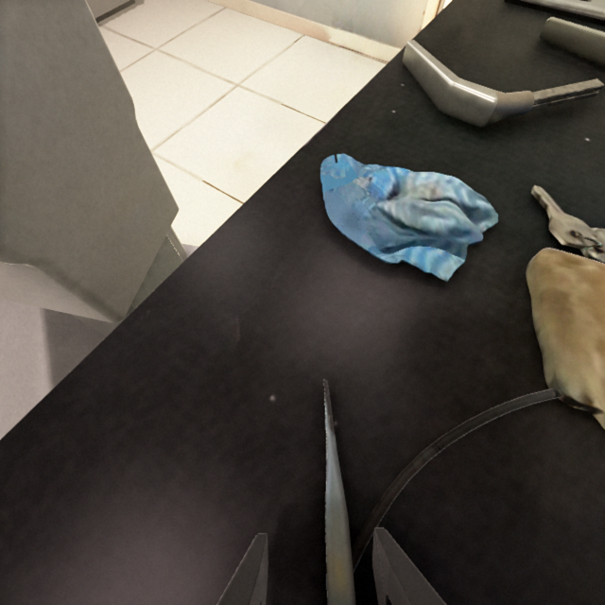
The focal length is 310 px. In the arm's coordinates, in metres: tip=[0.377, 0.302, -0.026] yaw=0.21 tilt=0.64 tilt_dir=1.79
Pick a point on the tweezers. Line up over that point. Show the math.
Tweezers: pixel (335, 527)
Spot straight below the gripper: (318, 538)
Offset right in the image ~ 0.005 m
Offset up in the image ~ 0.004 m
Image right, in the arm's axes = (cos(yaw), sin(yaw)) = (cos(0.21), sin(0.21)) = (0.978, 0.208)
Image up, in the arm's axes = (-sin(yaw), cos(yaw)) = (-0.208, 0.978)
Move = offset right * image right + offset up * image up = 0.005 * (0.978, 0.208) + 0.004 * (-0.208, 0.978) = (0.004, 0.005) m
New position = tip + move = (0.377, 0.302) + (0.004, 0.005) = (0.381, 0.307) m
Distance to move = sqrt(0.004**2 + 0.005**2) = 0.006 m
Lined up to begin with (within 0.02 m)? 0.006 < 0.02, so yes
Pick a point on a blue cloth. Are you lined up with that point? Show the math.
Blue cloth: pixel (381, 208)
Spot straight below the gripper: (318, 538)
Offset right in the image ~ 0.035 m
Offset up in the image ~ 0.141 m
Image right, in the arm's axes = (cos(yaw), sin(yaw)) = (cos(0.21), sin(0.21)) = (0.978, 0.208)
Image up, in the arm's axes = (-sin(yaw), cos(yaw)) = (-0.208, 0.978)
Move = offset right * image right + offset up * image up = 0.035 * (0.978, 0.208) + 0.141 * (-0.208, 0.978) = (0.005, 0.145) m
New position = tip + move = (0.377, 0.302) + (0.005, 0.145) = (0.382, 0.447) m
Distance to move = sqrt(0.005**2 + 0.145**2) = 0.145 m
Lined up (within 0.02 m)? 0.145 >= 0.02, so no
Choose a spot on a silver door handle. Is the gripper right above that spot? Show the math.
Silver door handle: pixel (467, 95)
Spot straight below the gripper: (318, 538)
Offset right in the image ~ 0.094 m
Offset up in the image ~ 0.223 m
Image right, in the arm's axes = (cos(yaw), sin(yaw)) = (cos(0.21), sin(0.21)) = (0.978, 0.208)
Image up, in the arm's axes = (-sin(yaw), cos(yaw)) = (-0.208, 0.978)
Move = offset right * image right + offset up * image up = 0.094 * (0.978, 0.208) + 0.223 * (-0.208, 0.978) = (0.046, 0.238) m
New position = tip + move = (0.377, 0.302) + (0.046, 0.238) = (0.423, 0.540) m
Distance to move = sqrt(0.046**2 + 0.238**2) = 0.242 m
Lined up (within 0.02 m)? 0.242 >= 0.02, so no
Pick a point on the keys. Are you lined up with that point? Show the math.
Keys: pixel (579, 236)
Spot straight below the gripper: (318, 538)
Offset right in the image ~ 0.132 m
Offset up in the image ~ 0.124 m
Image right, in the arm's axes = (cos(yaw), sin(yaw)) = (cos(0.21), sin(0.21)) = (0.978, 0.208)
Image up, in the arm's axes = (-sin(yaw), cos(yaw)) = (-0.208, 0.978)
Move = offset right * image right + offset up * image up = 0.132 * (0.978, 0.208) + 0.124 * (-0.208, 0.978) = (0.103, 0.149) m
New position = tip + move = (0.377, 0.302) + (0.103, 0.149) = (0.480, 0.451) m
Distance to move = sqrt(0.103**2 + 0.149**2) = 0.181 m
Lined up (within 0.02 m)? 0.181 >= 0.02, so no
